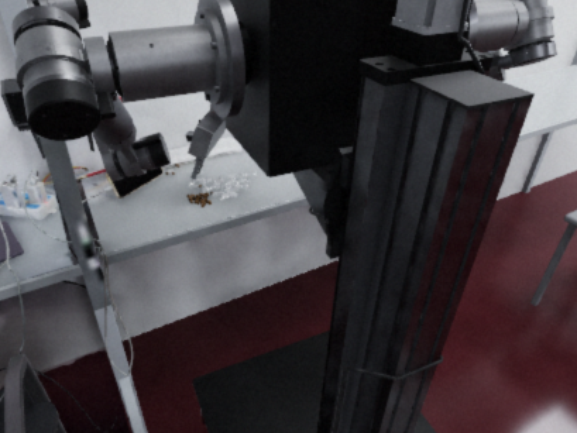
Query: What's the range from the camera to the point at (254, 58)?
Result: around 0.53 metres
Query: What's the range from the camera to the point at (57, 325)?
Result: around 1.45 metres
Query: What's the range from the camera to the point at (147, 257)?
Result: around 1.50 metres
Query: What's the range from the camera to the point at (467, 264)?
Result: around 0.53 metres
